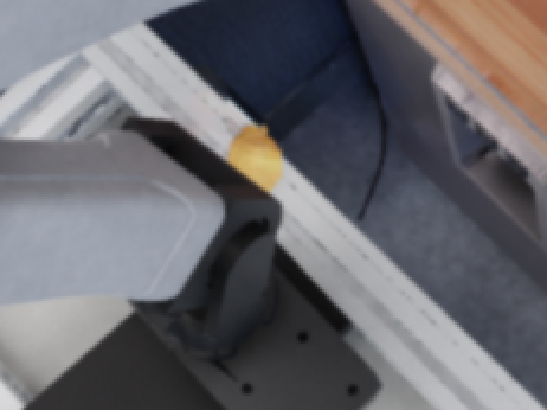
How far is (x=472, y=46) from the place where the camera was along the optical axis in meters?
0.820

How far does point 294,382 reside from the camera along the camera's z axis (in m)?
0.751

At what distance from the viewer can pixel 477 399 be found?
30.23 inches

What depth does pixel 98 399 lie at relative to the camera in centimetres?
79.6

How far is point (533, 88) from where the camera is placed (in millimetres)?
804

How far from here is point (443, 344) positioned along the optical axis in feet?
2.539

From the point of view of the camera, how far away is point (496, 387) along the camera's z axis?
0.760m

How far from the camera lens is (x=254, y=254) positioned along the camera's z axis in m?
0.663

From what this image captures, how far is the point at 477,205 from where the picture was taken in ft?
4.104
